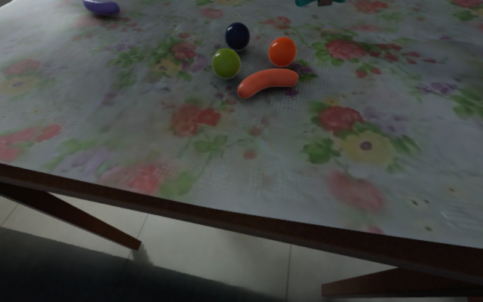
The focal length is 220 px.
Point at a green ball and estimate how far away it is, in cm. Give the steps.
Pixel: (222, 61)
Endpoints: (212, 63), (240, 63)
Size in the image = 240 - 212 = 28 px
Real size ≈ 3.1 cm
Distance = focal length * real size / size in the image = 220 * 3.1 / 28 = 24.4 cm
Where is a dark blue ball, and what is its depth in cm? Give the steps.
Pixel: (241, 32)
Endpoints: (225, 42), (248, 30)
Size in the image = sqrt((248 - 225)^2 + (42 - 30)^2) = 26 px
Real size ≈ 3.2 cm
Distance = focal length * real size / size in the image = 220 * 3.2 / 26 = 27.1 cm
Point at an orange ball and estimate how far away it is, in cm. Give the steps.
Pixel: (284, 53)
Endpoints: (268, 52), (296, 52)
Size in the image = 296 - 268 = 28 px
Real size ≈ 3.2 cm
Distance = focal length * real size / size in the image = 220 * 3.2 / 28 = 25.1 cm
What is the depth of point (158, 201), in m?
0.197
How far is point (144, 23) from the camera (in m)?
0.347
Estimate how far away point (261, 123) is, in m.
0.223
